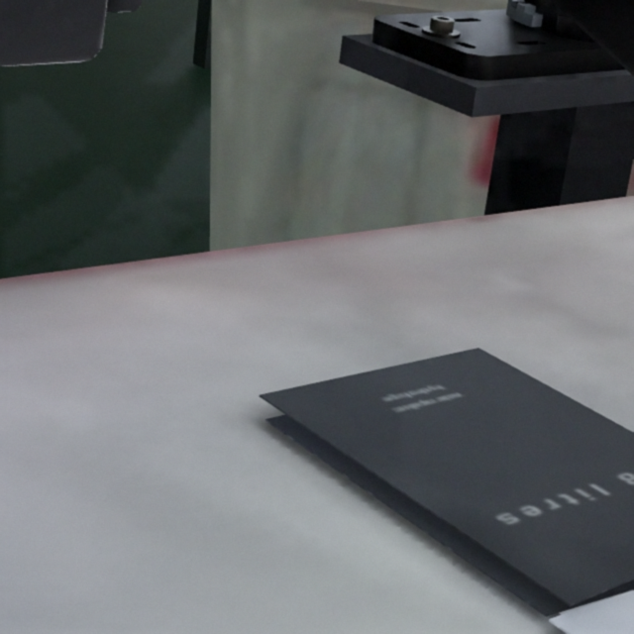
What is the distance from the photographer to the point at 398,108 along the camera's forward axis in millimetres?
1636

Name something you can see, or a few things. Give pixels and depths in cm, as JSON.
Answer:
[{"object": "dark grey tag", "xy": [405, 428], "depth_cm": 37.3}]

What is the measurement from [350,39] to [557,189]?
0.12 meters

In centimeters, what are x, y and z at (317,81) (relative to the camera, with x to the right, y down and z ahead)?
(0.0, -23.2, 163.1)

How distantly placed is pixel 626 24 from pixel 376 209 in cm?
141.8

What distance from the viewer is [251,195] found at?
1690mm

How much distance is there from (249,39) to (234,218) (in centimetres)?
19.1

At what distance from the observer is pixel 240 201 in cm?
169.4

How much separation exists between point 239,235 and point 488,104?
1.07m

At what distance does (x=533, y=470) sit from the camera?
361 millimetres

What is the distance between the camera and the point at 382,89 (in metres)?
1.63

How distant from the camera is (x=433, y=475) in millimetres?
353

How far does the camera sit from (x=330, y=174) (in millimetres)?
1671

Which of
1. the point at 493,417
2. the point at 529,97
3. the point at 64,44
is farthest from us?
the point at 529,97

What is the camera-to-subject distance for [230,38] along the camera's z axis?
5.325 ft

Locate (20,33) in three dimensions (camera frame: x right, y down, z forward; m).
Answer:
(-0.038, -0.036, 0.210)

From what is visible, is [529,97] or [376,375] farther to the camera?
[529,97]

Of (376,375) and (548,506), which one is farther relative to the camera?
(376,375)
